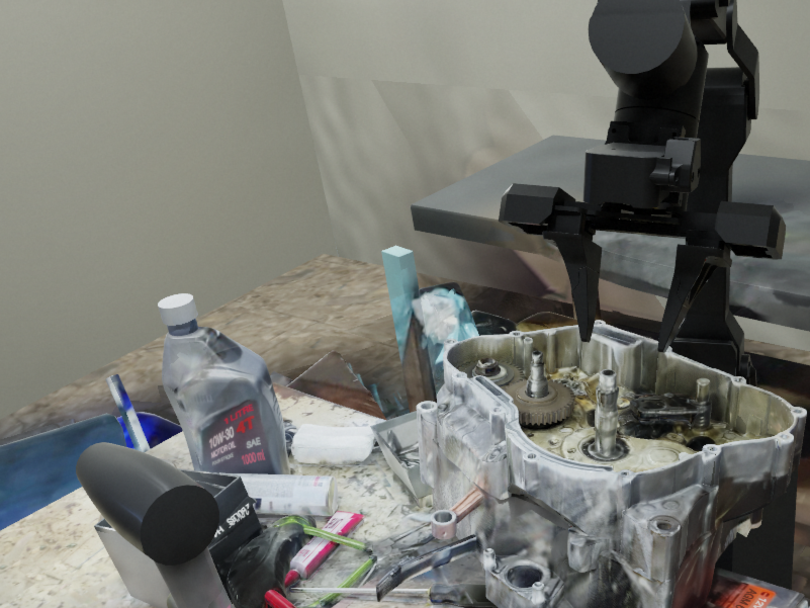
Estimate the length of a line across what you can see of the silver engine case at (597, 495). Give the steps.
True size ≈ 27.1 cm
Edges: (417, 437), (733, 540)
Size in pixels = √((733 − 417)² + (540 − 437)²) = 332 px
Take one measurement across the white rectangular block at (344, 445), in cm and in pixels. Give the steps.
True size ≈ 9.2 cm
Edges: (292, 442), (373, 447)
Size in pixels = √((373 − 292)² + (447 − 442)²) = 81 px
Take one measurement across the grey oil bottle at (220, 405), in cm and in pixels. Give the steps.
True size ≈ 10.4 cm
Edges: (178, 419), (274, 389)
Size in pixels = √((274 − 178)² + (419 − 389)²) = 101 px
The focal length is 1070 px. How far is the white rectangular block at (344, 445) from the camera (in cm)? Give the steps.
Distance = focal length × true size / size in pixels = 1070 × 9.2 / 81 = 121.5 cm
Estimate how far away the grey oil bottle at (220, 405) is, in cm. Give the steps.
Distance = focal length × true size / size in pixels = 1070 × 10.4 / 101 = 110.2 cm
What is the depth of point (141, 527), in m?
0.681
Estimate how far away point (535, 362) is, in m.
0.835
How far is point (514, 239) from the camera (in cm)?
197.6
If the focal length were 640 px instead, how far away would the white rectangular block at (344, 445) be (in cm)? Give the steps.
Distance = focal length × true size / size in pixels = 640 × 9.2 / 81 = 72.7 cm
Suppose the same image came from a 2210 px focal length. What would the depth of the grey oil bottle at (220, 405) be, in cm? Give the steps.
Distance = focal length × true size / size in pixels = 2210 × 10.4 / 101 = 227.6 cm
